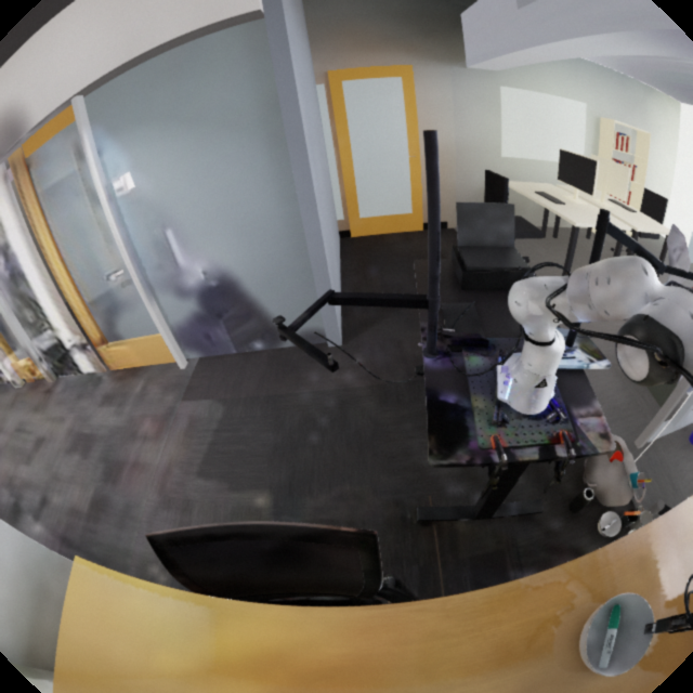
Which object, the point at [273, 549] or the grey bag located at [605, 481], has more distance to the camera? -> grey bag located at [605, 481]
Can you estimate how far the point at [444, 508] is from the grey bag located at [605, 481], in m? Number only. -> 0.850
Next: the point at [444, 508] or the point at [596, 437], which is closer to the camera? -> point at [596, 437]
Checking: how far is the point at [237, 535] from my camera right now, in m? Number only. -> 0.506
